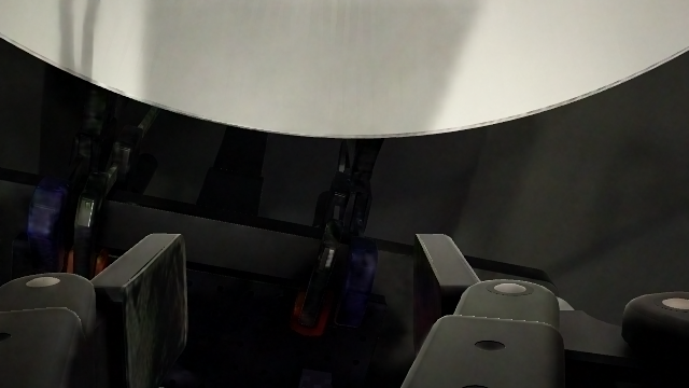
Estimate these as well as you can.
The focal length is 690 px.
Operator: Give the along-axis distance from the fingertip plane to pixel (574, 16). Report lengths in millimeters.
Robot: 365 millimeters forward.
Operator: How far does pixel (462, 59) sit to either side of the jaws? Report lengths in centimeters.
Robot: I'd say 9.2 centimeters right.
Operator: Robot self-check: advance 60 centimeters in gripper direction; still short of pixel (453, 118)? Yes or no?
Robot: no
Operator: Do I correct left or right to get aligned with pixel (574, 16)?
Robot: Pixel (574, 16)? right.
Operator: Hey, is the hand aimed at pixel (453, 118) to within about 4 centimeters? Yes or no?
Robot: no
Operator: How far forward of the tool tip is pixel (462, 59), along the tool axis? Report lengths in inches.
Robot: I'd say 14.5 inches.
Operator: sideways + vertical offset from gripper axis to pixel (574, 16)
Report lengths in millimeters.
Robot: Shift 169 millimeters right and 87 millimeters up.
